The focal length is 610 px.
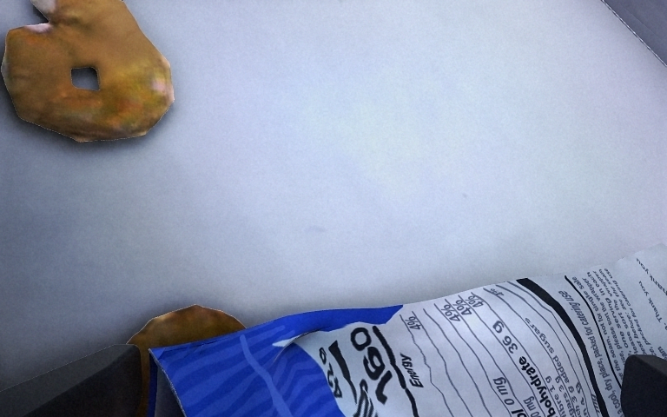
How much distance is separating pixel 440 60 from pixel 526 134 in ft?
0.15

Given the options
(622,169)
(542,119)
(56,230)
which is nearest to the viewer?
(56,230)

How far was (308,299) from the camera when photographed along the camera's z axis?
5.87 inches

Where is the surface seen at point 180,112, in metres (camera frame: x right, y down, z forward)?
(-0.038, -0.024, 0.151)

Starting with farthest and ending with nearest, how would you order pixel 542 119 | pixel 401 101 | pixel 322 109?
pixel 542 119, pixel 401 101, pixel 322 109

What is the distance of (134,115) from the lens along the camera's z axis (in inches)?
5.46

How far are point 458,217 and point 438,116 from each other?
0.125 feet

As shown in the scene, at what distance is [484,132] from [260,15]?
91 millimetres

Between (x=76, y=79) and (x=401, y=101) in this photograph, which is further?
(x=401, y=101)

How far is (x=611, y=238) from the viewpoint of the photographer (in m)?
0.24

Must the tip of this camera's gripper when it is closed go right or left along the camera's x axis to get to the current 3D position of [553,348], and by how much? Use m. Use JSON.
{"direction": "right", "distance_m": 0.041}

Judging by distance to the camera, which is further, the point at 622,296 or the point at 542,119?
the point at 542,119

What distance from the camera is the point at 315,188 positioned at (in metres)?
0.17

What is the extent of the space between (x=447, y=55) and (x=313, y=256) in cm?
11.2

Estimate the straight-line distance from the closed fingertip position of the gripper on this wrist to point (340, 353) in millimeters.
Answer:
20

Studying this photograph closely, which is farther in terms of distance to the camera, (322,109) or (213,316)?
(322,109)

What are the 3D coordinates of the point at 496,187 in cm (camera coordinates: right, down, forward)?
(5.6, -0.7, 21.1)

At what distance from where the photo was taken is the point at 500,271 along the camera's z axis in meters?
0.19

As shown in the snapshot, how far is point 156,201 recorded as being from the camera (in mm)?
138

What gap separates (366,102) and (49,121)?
0.10m

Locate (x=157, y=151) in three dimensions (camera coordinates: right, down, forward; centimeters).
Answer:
(-4.1, -1.3, 14.3)

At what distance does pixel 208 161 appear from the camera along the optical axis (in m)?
0.15

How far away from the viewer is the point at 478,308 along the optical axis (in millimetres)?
149

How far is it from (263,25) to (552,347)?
0.12 m

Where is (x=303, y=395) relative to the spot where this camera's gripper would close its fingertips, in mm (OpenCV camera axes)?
(-14, 4, 4)

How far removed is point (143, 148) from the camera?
14.1 cm
